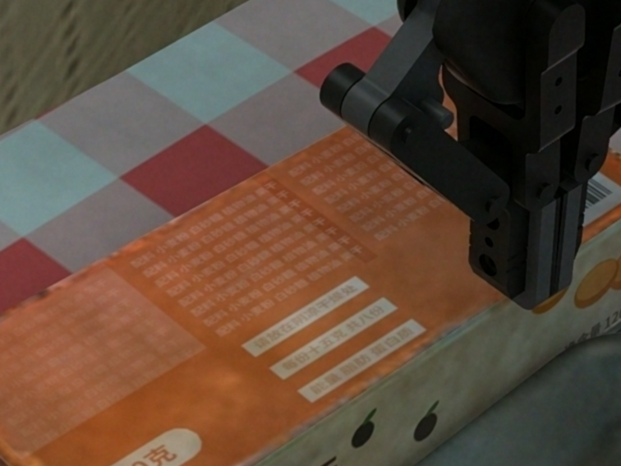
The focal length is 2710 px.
[request] please estimate depth for point column 594, row 403
(in millimeters)
[reply] 807
[request] how far is point column 594, row 403 from point column 242, row 235 in real life
(in millimeters)
[reply] 116
[request] So how far away from us is point column 431, row 207 in this picture? (in millimeters)
[reply] 811
[request] In terms of depth, which comes first from the camera: point column 444, row 69 or point column 590, row 247?
[reply] point column 444, row 69
[request] What's the depth of point column 242, row 235 in this frame? (in millimeters)
[reply] 800
[request] Report the depth value at point column 142, row 48. (in millimeters)
[reply] 1303
[request] How far is point column 431, row 207 located from point column 142, row 48? (in millimeters)
[reply] 513
